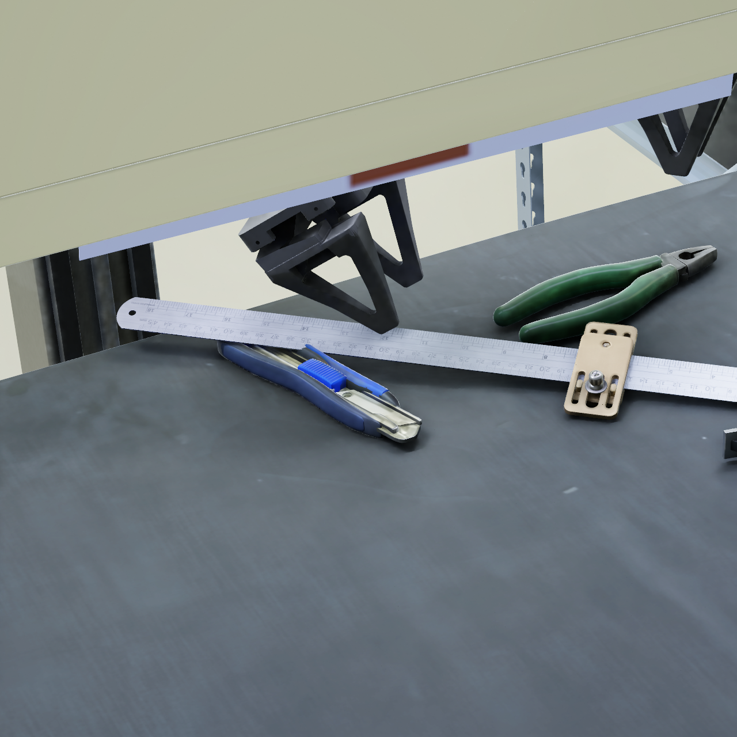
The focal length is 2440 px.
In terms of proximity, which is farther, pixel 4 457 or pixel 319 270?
pixel 319 270

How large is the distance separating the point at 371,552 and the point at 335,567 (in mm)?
23

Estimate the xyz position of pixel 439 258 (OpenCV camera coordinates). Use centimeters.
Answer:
(4.7, -7.3, 161.9)

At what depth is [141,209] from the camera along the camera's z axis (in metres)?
0.65

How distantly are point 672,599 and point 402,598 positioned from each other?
143mm

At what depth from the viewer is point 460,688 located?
1234mm

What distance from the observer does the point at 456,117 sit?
681 millimetres

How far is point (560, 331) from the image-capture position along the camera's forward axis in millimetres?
1510

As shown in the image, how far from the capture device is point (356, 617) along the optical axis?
4.233 feet

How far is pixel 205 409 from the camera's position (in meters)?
1.48

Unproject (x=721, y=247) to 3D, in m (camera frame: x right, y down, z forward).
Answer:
(0.233, -0.080, 1.608)

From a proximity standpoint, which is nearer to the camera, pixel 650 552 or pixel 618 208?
pixel 650 552

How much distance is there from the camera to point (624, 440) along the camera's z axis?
1.42 metres

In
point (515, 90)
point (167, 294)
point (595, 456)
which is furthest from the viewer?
point (167, 294)

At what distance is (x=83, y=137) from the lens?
0.63 m

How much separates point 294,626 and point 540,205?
1.66 metres

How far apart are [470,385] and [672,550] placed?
20.8 cm
